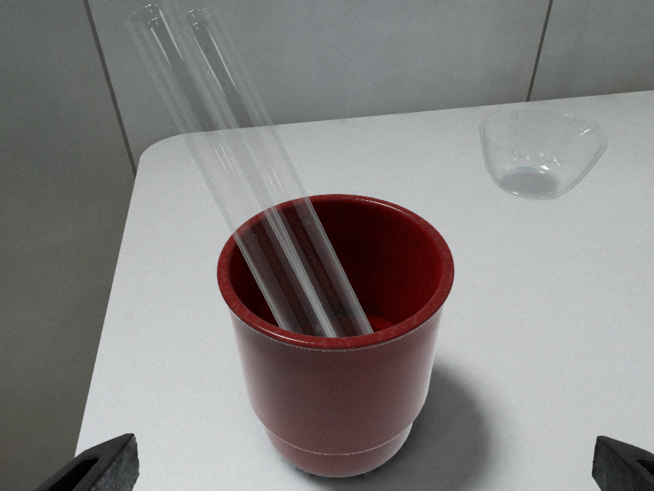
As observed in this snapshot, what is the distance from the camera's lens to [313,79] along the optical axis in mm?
453

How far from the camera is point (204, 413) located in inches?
8.90

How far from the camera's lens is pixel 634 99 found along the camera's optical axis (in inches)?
19.83

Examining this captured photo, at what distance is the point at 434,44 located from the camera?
457mm

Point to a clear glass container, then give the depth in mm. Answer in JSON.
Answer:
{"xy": [555, 155], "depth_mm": 385}

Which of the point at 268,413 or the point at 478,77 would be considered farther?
the point at 478,77

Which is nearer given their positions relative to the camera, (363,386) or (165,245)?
(363,386)

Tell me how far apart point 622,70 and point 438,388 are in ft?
1.504

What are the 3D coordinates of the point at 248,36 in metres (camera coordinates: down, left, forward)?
(-0.176, 0.066, 0.419)

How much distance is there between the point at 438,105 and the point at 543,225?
0.689 ft

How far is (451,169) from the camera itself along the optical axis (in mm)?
396

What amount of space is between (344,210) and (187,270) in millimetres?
140

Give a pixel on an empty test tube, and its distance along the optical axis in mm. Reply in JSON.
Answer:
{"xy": [185, 86], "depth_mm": 154}

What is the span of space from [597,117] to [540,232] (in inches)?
8.54

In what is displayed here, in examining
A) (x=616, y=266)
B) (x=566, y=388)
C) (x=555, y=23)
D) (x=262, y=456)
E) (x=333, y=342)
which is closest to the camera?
(x=333, y=342)

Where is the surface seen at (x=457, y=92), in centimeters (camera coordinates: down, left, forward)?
(-15.3, -13.0, 49.2)

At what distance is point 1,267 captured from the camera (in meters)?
0.496

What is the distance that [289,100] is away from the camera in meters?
0.460

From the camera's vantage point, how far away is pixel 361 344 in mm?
141
